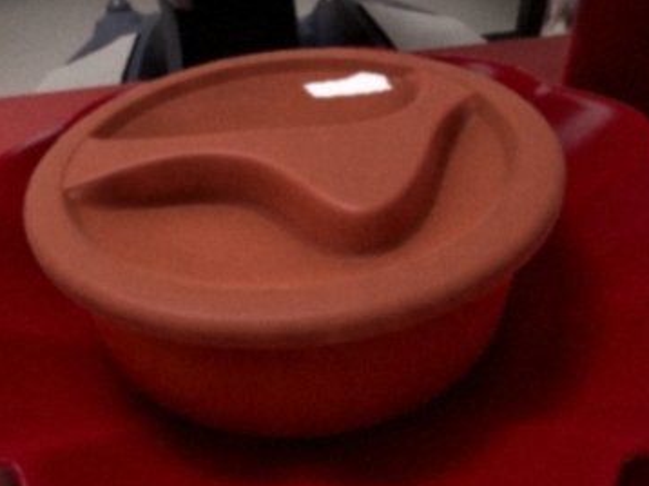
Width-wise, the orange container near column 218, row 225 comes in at 9.7 centimeters.
